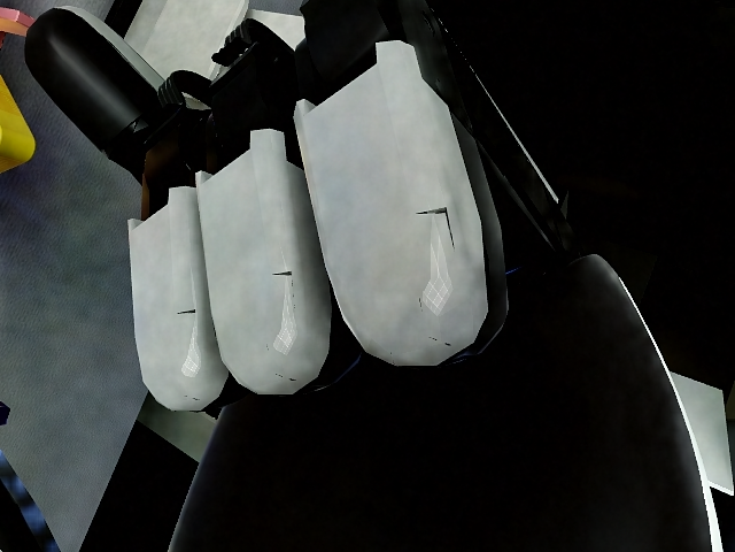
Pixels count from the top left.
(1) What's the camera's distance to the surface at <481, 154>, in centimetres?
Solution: 6.7 centimetres
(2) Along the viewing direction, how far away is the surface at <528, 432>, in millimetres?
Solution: 62 millimetres
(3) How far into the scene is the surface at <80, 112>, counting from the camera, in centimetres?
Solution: 10.4 centimetres
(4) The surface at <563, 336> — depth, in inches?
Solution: 2.7 inches
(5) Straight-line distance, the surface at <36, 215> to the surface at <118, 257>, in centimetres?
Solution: 4.5 centimetres
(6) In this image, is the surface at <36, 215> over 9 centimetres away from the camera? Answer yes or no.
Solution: Yes
